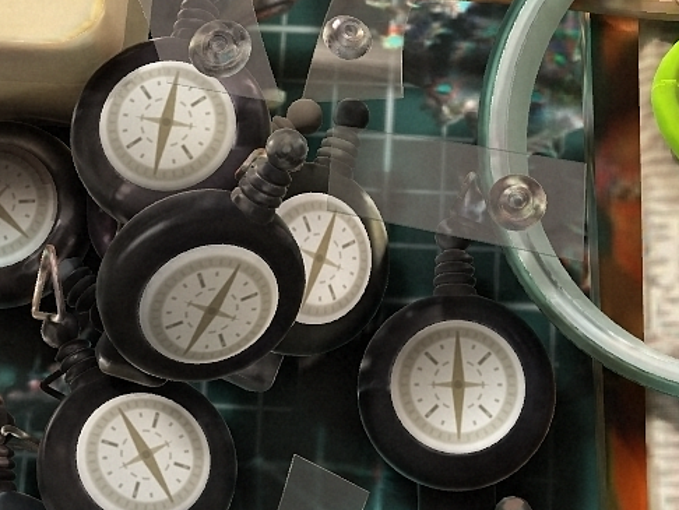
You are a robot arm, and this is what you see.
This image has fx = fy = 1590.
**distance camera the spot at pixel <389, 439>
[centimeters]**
Approximately 25.6 centimeters.

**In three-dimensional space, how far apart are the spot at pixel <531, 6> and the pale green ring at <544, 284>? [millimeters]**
Approximately 45 millimeters.

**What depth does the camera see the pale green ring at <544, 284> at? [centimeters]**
Approximately 25.3 centimeters.

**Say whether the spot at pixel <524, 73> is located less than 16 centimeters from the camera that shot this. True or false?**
False.

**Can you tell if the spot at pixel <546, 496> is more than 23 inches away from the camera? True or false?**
False.

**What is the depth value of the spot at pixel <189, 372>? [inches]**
Approximately 9.8 inches.

